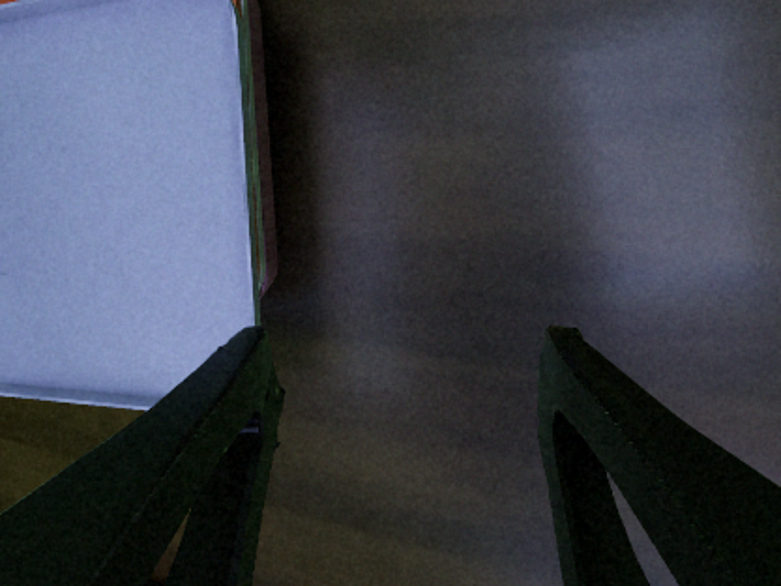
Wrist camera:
- How far left or right should I steer the arm to line up with the spot at pixel (452, 133), in inches?
= right 1.2
- Please find the distance between the pink tray @ (259, 107) and the gripper's fingertips. In inches, please. Just the number.
= 11.8
- Distance, please: fingertips to the lavender tray @ (30, 139). In inches, please. Just the number.
= 12.8
- Exercise: find the lateral displacement from the fingertips to the spot at pixel (34, 199). In inches, please.
= left 8.5
- how far forward must the claw go to be level with the spot at pixel (452, 133)
In inches, please. Just the number.
= 10.2
- In the approach direction, what's the distance between the fingertips and the spot at pixel (34, 199), in inches? Just the number.
= 8.6
